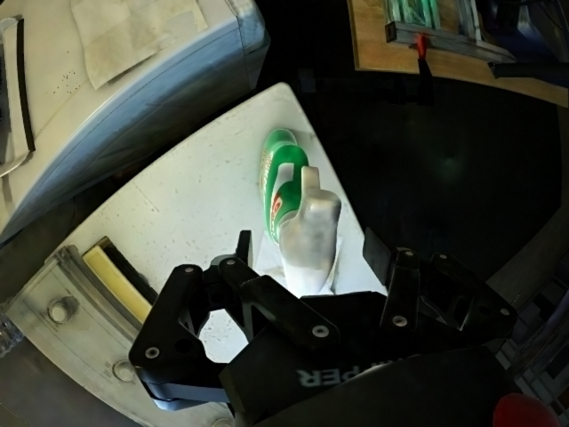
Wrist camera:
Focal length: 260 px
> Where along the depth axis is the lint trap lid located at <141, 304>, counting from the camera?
432 millimeters.
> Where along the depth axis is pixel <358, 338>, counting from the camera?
72 millimeters.
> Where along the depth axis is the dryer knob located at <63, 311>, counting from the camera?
329 millimeters.
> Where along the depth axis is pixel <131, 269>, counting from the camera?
429 millimeters.
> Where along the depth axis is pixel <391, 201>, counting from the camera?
1492 millimeters.
